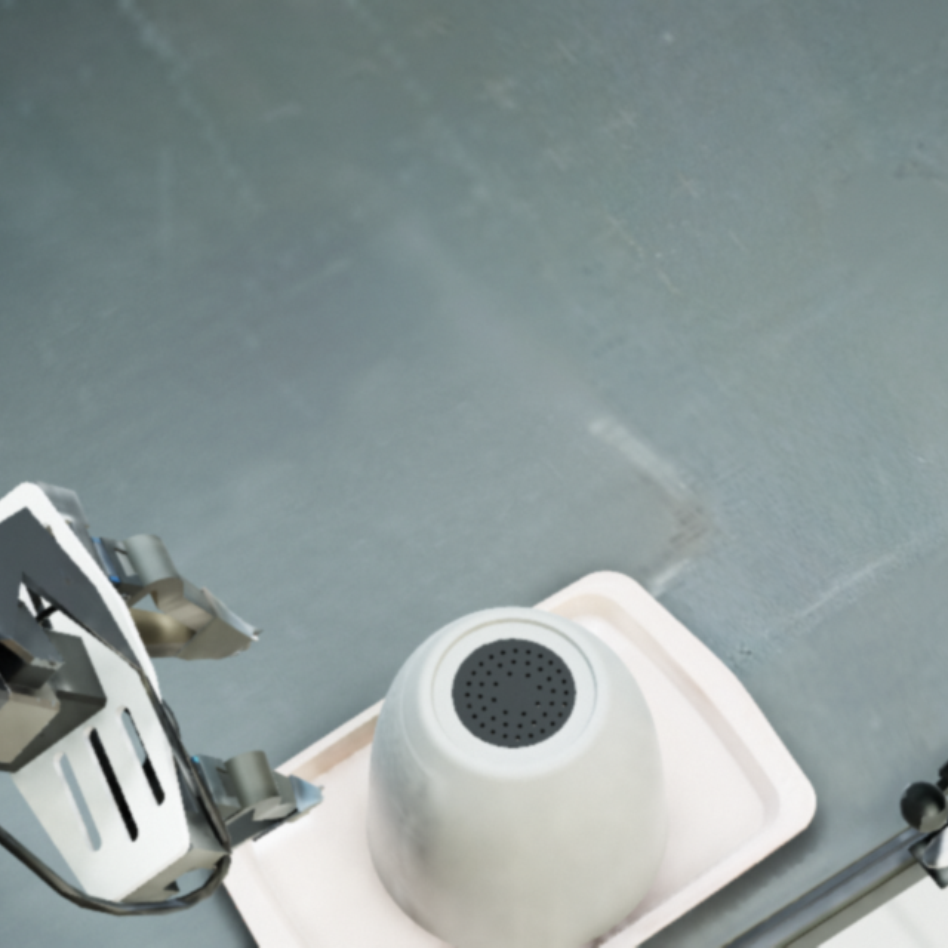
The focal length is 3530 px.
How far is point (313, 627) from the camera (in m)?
1.512
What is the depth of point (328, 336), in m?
1.593
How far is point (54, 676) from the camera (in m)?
1.168
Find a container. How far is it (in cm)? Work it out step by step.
Position in the image: (502, 824)
Opposite edges: (369, 777), (665, 777)
Size in the image = 665 - 369 = 296 px
Real size ≈ 11.7 cm
Depth = focal length * real size / size in the image = 3530 * 11.7 / 296 = 139.5 cm
